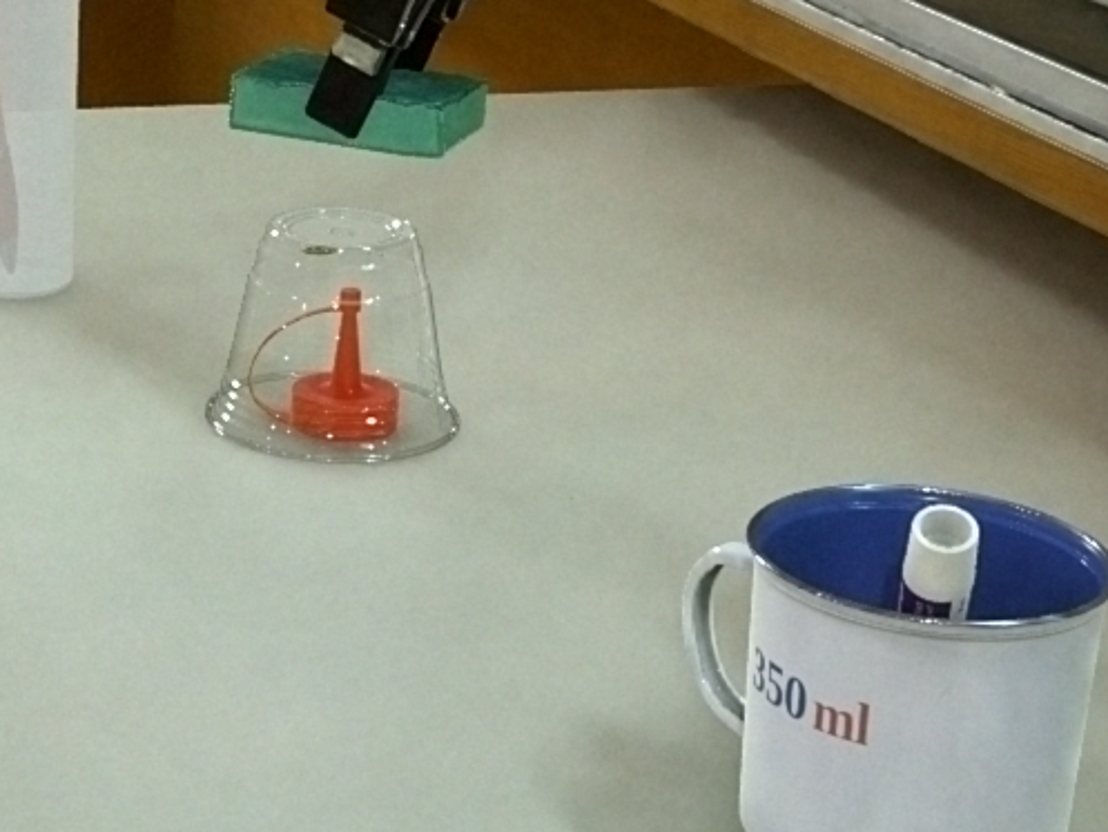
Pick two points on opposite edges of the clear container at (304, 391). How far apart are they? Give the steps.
Physical span ≈ 7.5 cm
Edges: (234, 335), (436, 335)
Span in pixels = 436 - 234 = 202 px
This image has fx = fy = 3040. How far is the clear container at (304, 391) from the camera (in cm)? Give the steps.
Distance = focal length × physical span / span in pixels = 3040 × 7.5 / 202 = 112.9 cm
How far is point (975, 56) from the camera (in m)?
1.257
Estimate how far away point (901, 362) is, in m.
1.246
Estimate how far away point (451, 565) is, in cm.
102.3
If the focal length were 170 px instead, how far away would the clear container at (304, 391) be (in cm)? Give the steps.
Distance = focal length × physical span / span in pixels = 170 × 7.5 / 202 = 6.3 cm
